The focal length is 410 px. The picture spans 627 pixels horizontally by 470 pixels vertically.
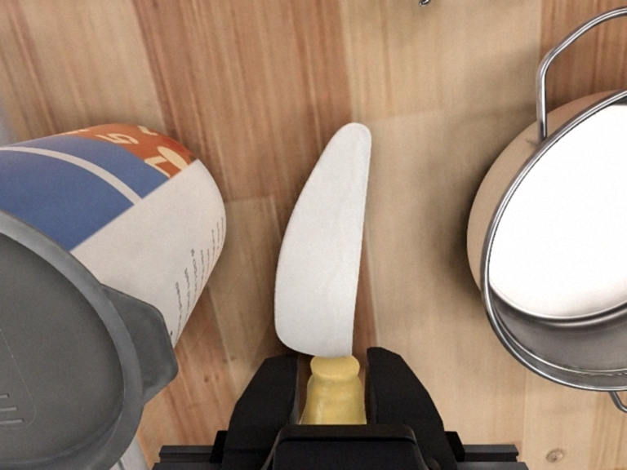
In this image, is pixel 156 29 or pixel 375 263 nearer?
pixel 156 29

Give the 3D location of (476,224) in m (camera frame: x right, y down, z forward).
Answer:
(0.052, -0.003, 0.131)

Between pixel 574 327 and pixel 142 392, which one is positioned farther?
pixel 574 327

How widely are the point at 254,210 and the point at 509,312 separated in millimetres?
101

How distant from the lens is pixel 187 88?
127 mm

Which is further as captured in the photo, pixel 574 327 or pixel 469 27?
pixel 574 327

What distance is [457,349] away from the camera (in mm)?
163

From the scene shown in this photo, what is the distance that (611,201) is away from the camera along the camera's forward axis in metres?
0.140

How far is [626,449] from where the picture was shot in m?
0.184

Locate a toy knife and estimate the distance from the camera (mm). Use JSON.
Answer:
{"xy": [304, 316], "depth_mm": 131}

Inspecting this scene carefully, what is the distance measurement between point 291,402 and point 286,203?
0.063 metres

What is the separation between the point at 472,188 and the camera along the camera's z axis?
5.49 inches

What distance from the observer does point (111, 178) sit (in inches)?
3.34

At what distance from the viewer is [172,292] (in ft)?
0.279

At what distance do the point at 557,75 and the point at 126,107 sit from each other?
5.31 inches

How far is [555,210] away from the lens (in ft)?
0.463

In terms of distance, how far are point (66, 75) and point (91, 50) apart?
1.1cm

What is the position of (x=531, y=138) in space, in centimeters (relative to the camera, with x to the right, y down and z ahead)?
(6.1, -2.7, 11.5)
